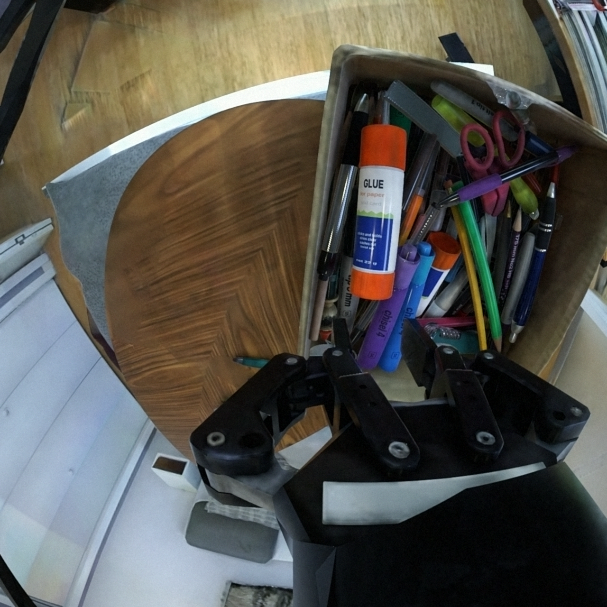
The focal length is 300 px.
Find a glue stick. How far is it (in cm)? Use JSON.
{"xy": [384, 244], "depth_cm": 16.3}
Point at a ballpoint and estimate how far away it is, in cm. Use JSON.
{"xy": [535, 268], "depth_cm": 17.9}
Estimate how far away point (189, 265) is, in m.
0.306
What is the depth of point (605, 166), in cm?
11.0
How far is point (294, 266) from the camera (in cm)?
28.9
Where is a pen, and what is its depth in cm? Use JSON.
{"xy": [516, 171], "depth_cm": 15.0}
